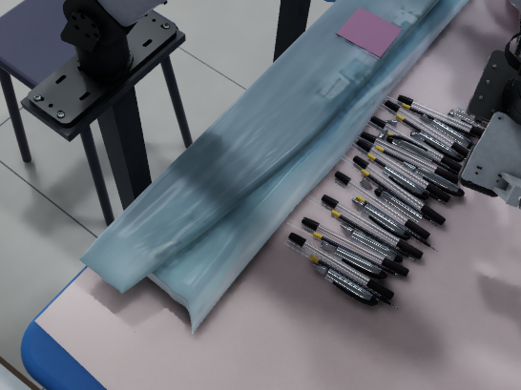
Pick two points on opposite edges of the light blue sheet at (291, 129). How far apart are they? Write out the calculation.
Real span: about 13.6 cm
Edge pixels: (245, 90), (334, 165)
Span in the image = sqrt((334 - 245)^2 + (165 - 90)^2) = 116 px
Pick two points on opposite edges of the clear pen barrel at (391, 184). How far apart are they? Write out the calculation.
Real span: about 12.4 cm
Edge pixels: (354, 157), (443, 222)
Span in the image = sqrt((443 - 354)^2 + (222 - 157)^2) = 110 px
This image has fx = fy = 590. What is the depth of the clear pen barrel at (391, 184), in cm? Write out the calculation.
Distance = focal length * real span / span in the image = 590 * 12.4 / 110 = 66.5 cm
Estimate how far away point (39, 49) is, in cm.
114.8
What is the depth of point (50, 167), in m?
1.532
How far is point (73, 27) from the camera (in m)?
0.624
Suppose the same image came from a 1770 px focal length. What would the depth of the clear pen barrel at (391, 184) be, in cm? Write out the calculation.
Distance = focal length * real span / span in the image = 1770 * 12.4 / 110 = 199.5 cm
